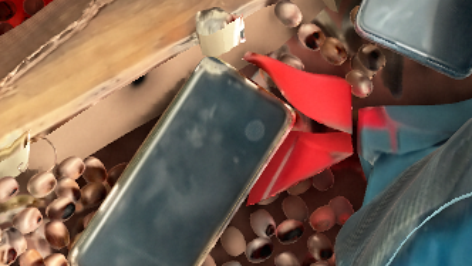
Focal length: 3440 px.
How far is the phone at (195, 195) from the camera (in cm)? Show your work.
Actual span: about 6.4 cm
Edge pixels: (135, 155), (231, 219)
Span in the image = sqrt((231 - 135)^2 + (219 - 155)^2) = 115 px
Depth = focal length * actual span / span in the image = 3440 * 6.4 / 115 = 191.4 cm
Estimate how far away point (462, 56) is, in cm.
184.3
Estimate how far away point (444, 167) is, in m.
1.804
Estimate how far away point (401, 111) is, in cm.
188.1
